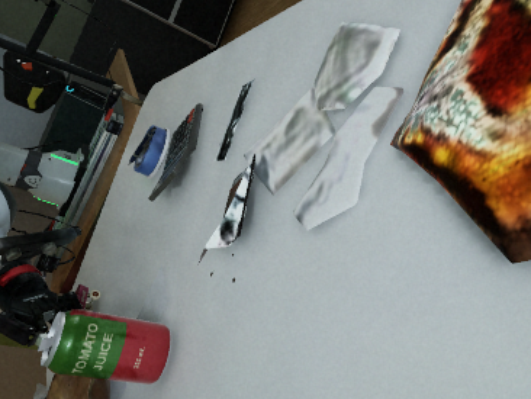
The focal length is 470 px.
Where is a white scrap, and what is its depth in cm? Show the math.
Pixel: (361, 129)
Opposite edges: (314, 226), (389, 87)
Span in pixels = √((389 − 314)² + (226 − 87)²) = 158 px
Physical span ≈ 11.9 cm
Distance = focal length × physical span / span in pixels = 470 × 11.9 / 158 = 35.4 cm
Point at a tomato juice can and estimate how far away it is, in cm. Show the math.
Pixel: (147, 348)
Opposite edges: (45, 339), (169, 353)
Span in pixels = √((169 − 45)² + (353 − 339)²) = 125 px
Physical span ≈ 12.6 cm
Distance = focal length × physical span / span in pixels = 470 × 12.6 / 125 = 47.4 cm
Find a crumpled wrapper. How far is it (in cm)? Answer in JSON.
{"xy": [234, 216], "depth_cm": 47.4}
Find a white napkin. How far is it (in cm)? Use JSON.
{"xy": [309, 137], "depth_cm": 42.6}
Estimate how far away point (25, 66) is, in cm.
139.3
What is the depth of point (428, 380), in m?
0.240
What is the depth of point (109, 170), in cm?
132.6
